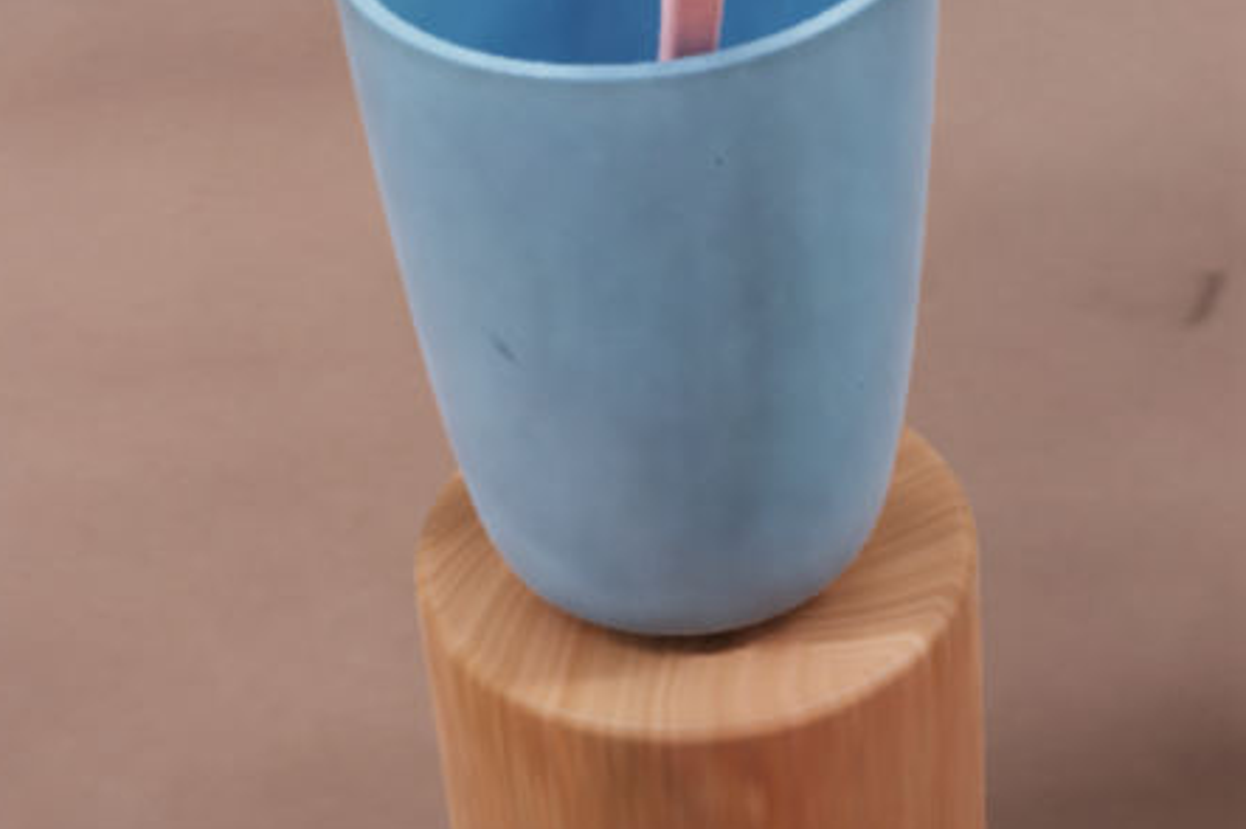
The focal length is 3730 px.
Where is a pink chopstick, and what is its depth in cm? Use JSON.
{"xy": [690, 1], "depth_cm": 44.0}
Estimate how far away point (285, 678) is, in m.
0.71
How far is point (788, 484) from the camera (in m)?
0.50
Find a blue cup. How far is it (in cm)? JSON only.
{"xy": [743, 273], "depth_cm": 47.0}
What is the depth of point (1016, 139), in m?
0.83
